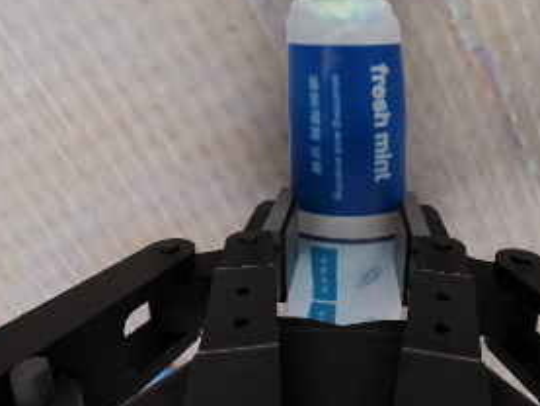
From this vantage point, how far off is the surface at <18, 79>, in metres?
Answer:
0.186
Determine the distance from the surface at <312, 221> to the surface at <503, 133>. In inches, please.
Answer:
3.4
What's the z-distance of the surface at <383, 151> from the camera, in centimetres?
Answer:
12.6
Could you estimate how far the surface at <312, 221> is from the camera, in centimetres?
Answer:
14.3
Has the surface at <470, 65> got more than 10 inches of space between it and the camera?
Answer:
no
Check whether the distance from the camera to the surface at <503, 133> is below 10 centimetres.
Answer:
no
